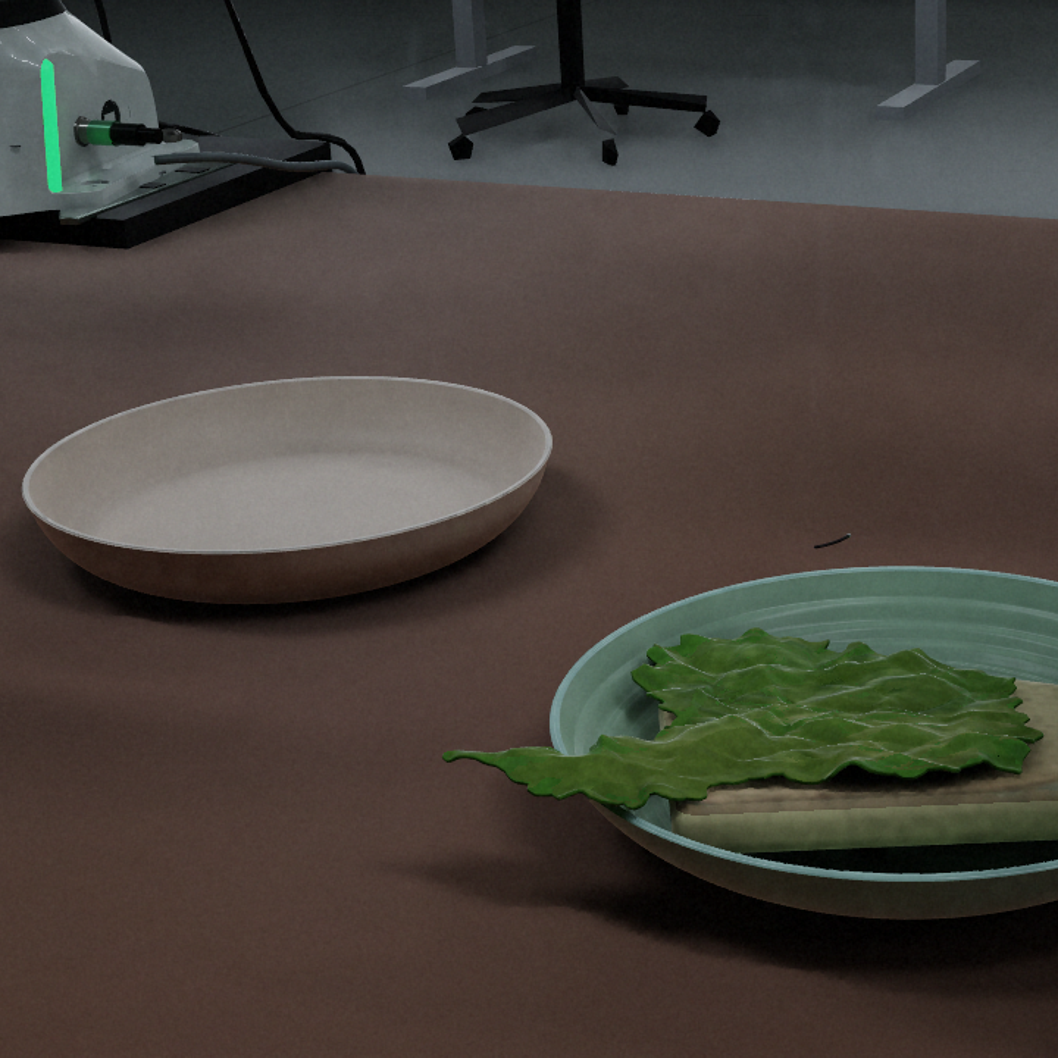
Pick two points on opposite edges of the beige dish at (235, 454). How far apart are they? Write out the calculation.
True span ~ 19.5 cm
Edges: (29, 510), (545, 471)
Span in pixels = sqrt((545 - 29)**2 + (510 - 471)**2) = 517 px
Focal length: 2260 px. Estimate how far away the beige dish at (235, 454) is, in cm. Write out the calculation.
Distance = focal length * true span / span in pixels = 2260 * 19.5 / 517 = 85.2 cm
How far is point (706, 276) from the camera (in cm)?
119.8
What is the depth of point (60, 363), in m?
1.092
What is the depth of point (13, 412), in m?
1.023
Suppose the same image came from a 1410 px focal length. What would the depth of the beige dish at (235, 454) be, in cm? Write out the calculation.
Distance = focal length * true span / span in pixels = 1410 * 19.5 / 517 = 53.2 cm
